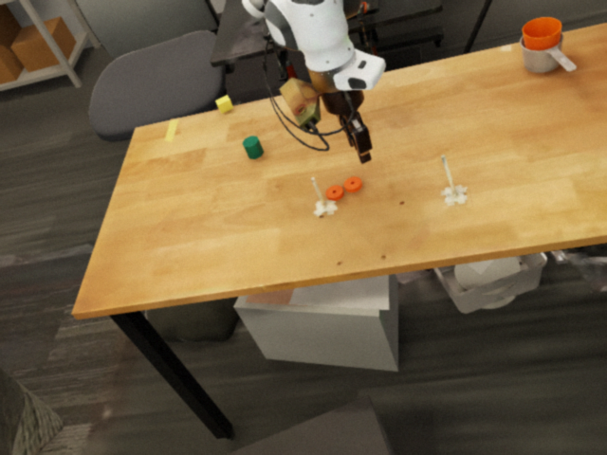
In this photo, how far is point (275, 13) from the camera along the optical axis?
1090mm

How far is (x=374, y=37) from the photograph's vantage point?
2740mm

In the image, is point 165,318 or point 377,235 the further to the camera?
point 165,318

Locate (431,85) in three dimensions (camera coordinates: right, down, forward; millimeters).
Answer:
(288, -320, 1454)

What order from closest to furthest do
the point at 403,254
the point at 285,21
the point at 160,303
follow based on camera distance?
the point at 285,21 < the point at 403,254 < the point at 160,303

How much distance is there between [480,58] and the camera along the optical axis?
1.469 meters

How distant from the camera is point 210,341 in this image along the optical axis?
205.3cm

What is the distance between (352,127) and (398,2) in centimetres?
58.7

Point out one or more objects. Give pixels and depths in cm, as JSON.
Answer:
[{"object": "grey measuring cup", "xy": [545, 62], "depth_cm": 134.7}, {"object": "green block", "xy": [254, 145], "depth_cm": 143.2}, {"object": "peg stand", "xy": [454, 191], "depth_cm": 119.6}, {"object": "orange cup", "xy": [538, 33], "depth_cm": 137.9}]

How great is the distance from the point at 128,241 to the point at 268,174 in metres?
0.336

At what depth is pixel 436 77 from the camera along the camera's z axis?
1.469 m

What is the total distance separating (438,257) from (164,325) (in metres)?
1.185

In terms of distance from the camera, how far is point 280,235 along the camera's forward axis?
50.02 inches

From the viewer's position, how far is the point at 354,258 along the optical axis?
117.6 cm

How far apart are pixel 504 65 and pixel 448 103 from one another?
0.534ft

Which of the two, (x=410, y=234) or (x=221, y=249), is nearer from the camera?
(x=410, y=234)

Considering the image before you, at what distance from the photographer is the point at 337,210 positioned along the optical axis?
1271 millimetres

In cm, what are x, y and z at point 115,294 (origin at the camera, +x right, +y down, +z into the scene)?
(-37.9, 13.4, 129.3)
